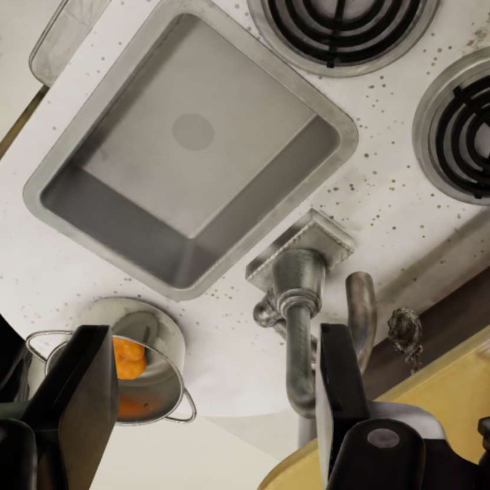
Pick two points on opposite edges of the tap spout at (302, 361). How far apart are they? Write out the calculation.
Actual span ≈ 1.9 cm
Edge pixels: (286, 363), (311, 361)
Apparent span = √((311 − 286)² + (363 − 361)²) = 25 px
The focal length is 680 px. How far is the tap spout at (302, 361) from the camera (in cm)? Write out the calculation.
Depth = focal length × actual span / apparent span = 680 × 1.9 / 25 = 51.7 cm
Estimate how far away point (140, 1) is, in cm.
47.9
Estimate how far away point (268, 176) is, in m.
0.619
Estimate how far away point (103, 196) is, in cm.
64.6
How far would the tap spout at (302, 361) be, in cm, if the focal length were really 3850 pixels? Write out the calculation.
Depth = focal length × actual span / apparent span = 3850 × 1.9 / 25 = 292.6 cm
